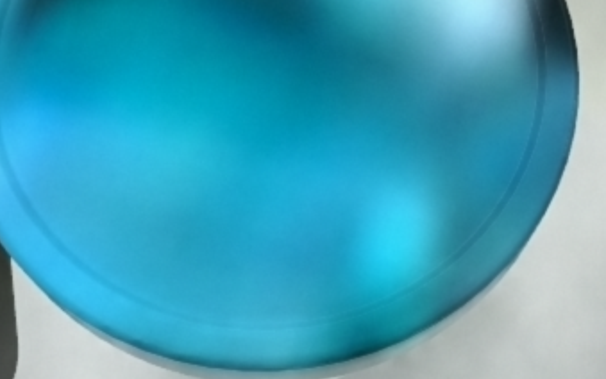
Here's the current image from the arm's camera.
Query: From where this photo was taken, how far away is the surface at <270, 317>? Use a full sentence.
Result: The depth at the surface at <270, 317> is 117 mm.
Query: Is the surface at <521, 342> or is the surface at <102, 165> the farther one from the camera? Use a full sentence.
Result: Of the surface at <521, 342> and the surface at <102, 165>, the one with the larger depth is the surface at <521, 342>.
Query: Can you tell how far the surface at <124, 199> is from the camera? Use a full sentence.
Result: Relative to the camera, the surface at <124, 199> sits at a depth of 121 mm.
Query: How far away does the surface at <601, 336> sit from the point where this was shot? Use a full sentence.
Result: The camera is separated from the surface at <601, 336> by 192 mm.
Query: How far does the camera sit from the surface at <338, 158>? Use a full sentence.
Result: From the look of it, the surface at <338, 158> is 122 mm from the camera.
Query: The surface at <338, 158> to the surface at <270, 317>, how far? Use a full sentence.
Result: The straight-line distance between the surface at <338, 158> and the surface at <270, 317> is 19 mm.
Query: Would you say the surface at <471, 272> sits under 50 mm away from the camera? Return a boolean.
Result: false
